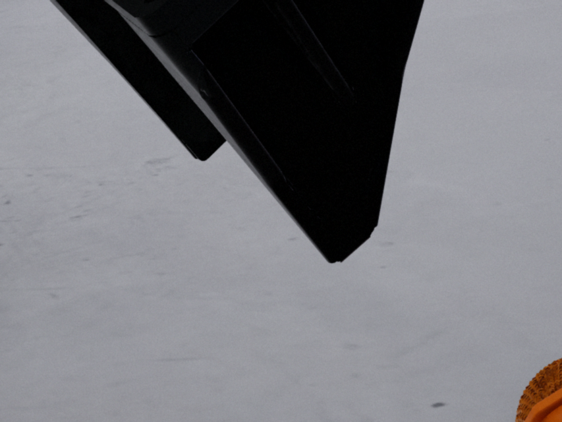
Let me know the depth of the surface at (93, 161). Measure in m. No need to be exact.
I'd estimate 1.01 metres.
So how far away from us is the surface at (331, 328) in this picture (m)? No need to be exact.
Approximately 0.84 metres.
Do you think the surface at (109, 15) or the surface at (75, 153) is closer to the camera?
I'd say the surface at (109, 15).
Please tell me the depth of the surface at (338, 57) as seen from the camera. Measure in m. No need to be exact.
0.46 metres from the camera.
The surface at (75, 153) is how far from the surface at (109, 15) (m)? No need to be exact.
Close to 0.50 metres.
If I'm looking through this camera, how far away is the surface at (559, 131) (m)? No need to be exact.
0.99 metres or so.
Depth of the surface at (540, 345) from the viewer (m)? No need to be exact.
0.81 metres, roughly.
